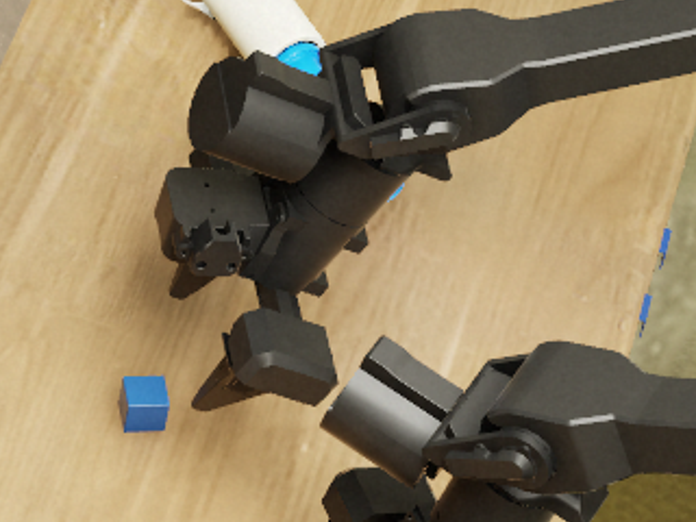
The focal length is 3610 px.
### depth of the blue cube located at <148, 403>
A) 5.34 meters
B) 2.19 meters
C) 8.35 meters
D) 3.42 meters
B

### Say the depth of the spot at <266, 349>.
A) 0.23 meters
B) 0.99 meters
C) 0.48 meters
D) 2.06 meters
D

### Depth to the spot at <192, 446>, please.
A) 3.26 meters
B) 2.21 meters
B

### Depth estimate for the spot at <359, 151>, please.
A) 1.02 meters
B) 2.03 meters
B

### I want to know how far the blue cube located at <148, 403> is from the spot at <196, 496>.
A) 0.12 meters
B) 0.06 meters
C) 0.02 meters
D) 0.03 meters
B

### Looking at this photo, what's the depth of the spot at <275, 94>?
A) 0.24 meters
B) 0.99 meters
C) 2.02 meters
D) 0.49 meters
C

